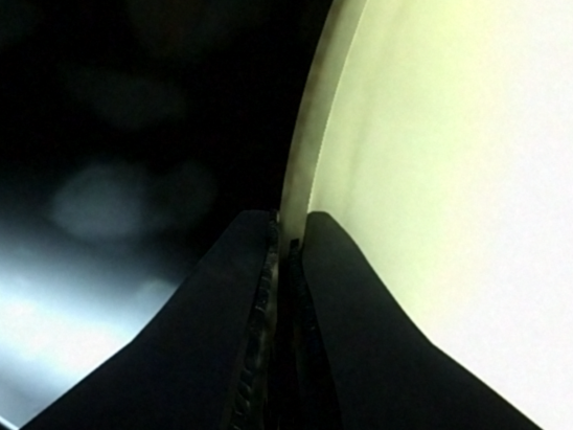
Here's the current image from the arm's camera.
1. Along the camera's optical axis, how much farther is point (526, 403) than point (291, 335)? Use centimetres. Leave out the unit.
4.3
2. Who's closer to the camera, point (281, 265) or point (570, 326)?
point (281, 265)
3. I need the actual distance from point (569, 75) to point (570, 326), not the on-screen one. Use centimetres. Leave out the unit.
4.0
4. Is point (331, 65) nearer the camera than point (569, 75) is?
yes
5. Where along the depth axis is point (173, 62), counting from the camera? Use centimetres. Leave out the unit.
10.5
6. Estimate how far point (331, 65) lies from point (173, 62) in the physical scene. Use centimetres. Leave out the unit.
4.6
